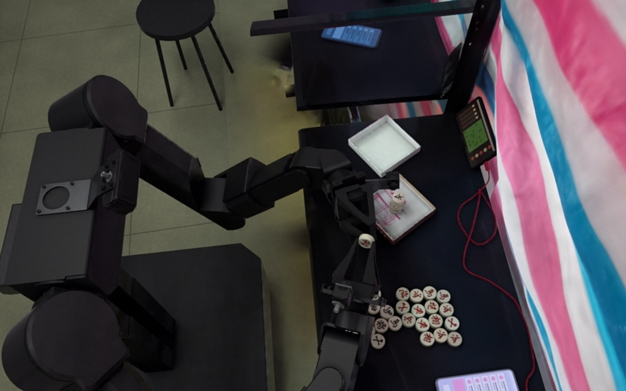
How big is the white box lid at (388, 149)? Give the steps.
True span ≈ 12.4 cm
Endpoints: (366, 127), (402, 163)
Span in the image = √((402 − 366)² + (163 − 127)²) = 51 px
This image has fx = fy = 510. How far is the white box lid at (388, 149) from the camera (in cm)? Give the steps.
Depth = focal length × true span ÷ span in the image = 510 × 12.4 ÷ 51 = 124.0 cm
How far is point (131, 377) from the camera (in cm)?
70.4
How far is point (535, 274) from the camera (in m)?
0.81
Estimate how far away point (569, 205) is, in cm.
67.2
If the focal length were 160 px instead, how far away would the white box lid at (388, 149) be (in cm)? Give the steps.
Depth = focal length × true span ÷ span in the image = 160 × 12.4 ÷ 51 = 38.9 cm
